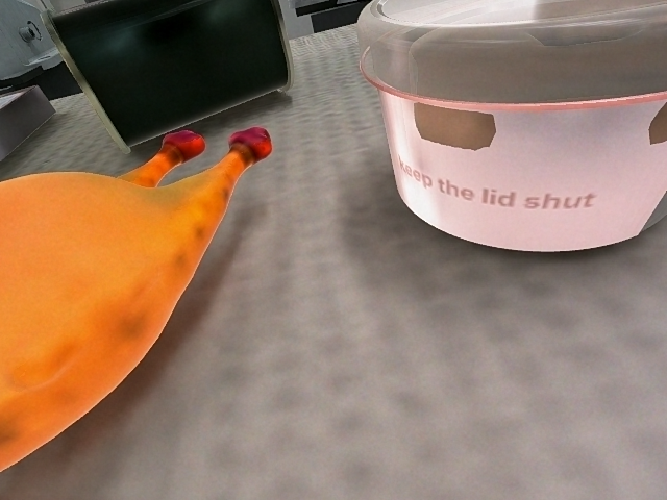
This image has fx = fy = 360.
**Please report the distance between the lens and the luncheon meat can seen at 181,71.**
15.8 cm

**What's the 3D distance the luncheon meat can seen at 181,71 to point 389,134?**
11.7 cm

**Of point 45,11 and the orange rubber chicken seen at 77,260, is the latter farther from the camera?**
no

**Report the depth value at the round tub seen at 439,130.**
6.9 cm

**Point 389,134 vs point 321,454: is the first one farther from the camera?**
yes

**What's the camera depth reading for point 172,338?**
8.7 cm

